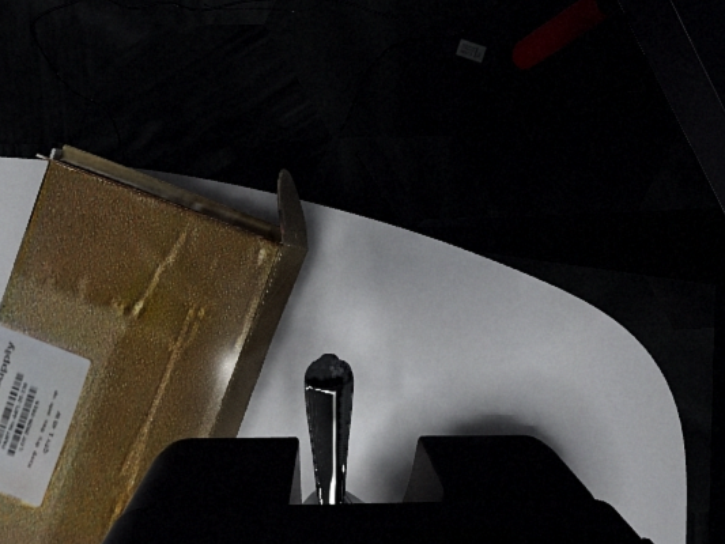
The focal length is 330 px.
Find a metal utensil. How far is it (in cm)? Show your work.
Position in the image: (324, 401)
Edge pixels: (308, 429), (349, 429)
Size in pixels = 349 - 308 = 41 px
Physical size ≈ 1.6 cm
Distance = focal length · physical size / size in pixels = 330 · 1.6 / 41 = 12.9 cm
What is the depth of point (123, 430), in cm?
15.3
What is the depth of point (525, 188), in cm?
101.0
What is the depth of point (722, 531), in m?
1.086
